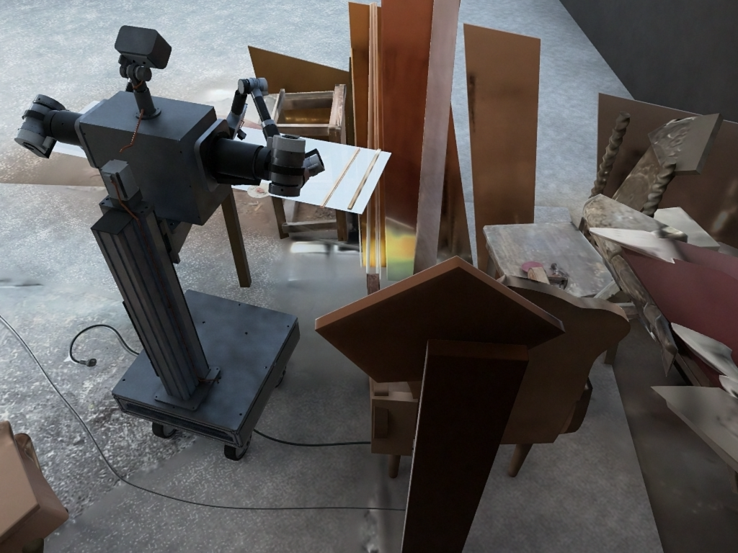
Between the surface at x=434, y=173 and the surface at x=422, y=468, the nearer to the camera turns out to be the surface at x=422, y=468.
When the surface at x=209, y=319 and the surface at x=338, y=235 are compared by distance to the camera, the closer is the surface at x=209, y=319.
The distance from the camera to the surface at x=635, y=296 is 153 centimeters.
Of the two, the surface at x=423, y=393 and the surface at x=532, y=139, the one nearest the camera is the surface at x=423, y=393.
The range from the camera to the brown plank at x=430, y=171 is 234 centimeters.
